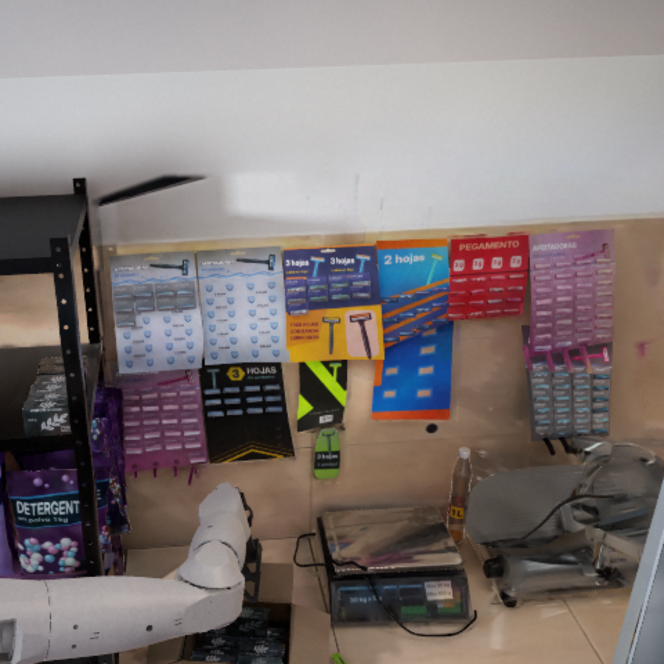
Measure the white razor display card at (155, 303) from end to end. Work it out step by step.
Physical size ≈ 29.5 cm
Opposite edges: (152, 253), (161, 370)
Size in the image = √((161 − 152)² + (370 − 253)²) = 117 px
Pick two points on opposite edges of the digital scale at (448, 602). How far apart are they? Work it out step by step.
Physical size ≈ 23.1 cm
Opposite edges: (379, 598), (470, 593)
Size in the image = √((470 − 379)² + (598 − 593)²) = 91 px
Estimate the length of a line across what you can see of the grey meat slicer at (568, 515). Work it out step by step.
Physical size ≈ 32.8 cm
Opposite edges: (560, 465), (581, 593)
Size in the image = √((581 − 560)² + (593 − 465)²) = 130 px
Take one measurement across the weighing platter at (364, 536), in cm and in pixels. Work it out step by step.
Physical size ≈ 33.2 cm
Opposite edges: (328, 543), (452, 537)
Size in the image = √((452 − 328)² + (543 − 537)²) = 124 px
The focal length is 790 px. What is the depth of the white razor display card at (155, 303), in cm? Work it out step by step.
Depth = focal length × physical size ÷ size in the image = 790 × 29.5 ÷ 117 = 199.2 cm
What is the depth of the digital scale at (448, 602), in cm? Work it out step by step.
Depth = focal length × physical size ÷ size in the image = 790 × 23.1 ÷ 91 = 200.5 cm
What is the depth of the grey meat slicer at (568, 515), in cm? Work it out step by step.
Depth = focal length × physical size ÷ size in the image = 790 × 32.8 ÷ 130 = 199.3 cm
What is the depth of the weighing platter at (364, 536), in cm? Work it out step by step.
Depth = focal length × physical size ÷ size in the image = 790 × 33.2 ÷ 124 = 211.5 cm
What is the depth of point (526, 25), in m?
1.741
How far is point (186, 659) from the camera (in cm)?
179.9
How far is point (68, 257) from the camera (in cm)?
143.6
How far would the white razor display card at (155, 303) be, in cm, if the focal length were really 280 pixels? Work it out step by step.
Depth = focal length × physical size ÷ size in the image = 280 × 29.5 ÷ 117 = 70.6 cm
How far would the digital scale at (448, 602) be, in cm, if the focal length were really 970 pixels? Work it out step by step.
Depth = focal length × physical size ÷ size in the image = 970 × 23.1 ÷ 91 = 246.2 cm
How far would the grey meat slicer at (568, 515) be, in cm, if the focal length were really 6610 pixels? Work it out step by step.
Depth = focal length × physical size ÷ size in the image = 6610 × 32.8 ÷ 130 = 1667.8 cm
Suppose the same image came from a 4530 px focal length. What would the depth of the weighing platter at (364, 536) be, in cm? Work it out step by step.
Depth = focal length × physical size ÷ size in the image = 4530 × 33.2 ÷ 124 = 1212.9 cm
